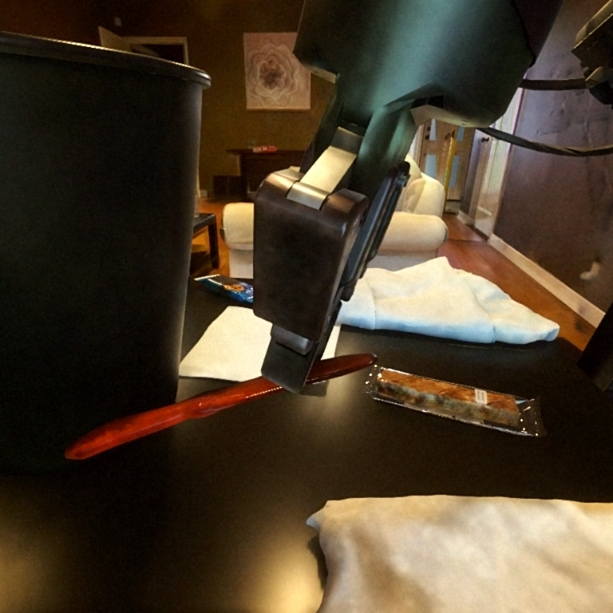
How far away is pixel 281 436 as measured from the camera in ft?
1.08

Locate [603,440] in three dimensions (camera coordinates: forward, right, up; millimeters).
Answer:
(333, 256, -115)

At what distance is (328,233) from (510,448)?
310 mm

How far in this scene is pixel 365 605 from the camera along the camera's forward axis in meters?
0.18

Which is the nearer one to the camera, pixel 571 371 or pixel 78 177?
pixel 78 177

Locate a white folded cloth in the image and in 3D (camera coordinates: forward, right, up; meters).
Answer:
[429,295], at (0.552, 0.176, 0.015)

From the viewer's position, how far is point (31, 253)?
19.9 cm

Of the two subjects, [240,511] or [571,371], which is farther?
[571,371]

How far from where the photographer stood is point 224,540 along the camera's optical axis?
0.25 metres

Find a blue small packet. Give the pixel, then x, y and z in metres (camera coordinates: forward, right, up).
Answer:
[216,285], at (0.600, -0.139, 0.033)

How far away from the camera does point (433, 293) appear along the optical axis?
0.56 metres

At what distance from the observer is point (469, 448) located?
0.32 metres

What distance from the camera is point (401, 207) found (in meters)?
2.01

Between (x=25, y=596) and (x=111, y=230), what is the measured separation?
209mm

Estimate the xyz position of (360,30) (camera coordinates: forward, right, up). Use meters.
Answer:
(0.106, 0.015, 0.075)

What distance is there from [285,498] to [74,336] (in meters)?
0.18

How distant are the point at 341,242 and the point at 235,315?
0.45 metres

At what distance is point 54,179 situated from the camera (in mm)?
189

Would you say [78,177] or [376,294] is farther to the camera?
[376,294]

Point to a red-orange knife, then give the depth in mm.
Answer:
(229, 393), 200 mm
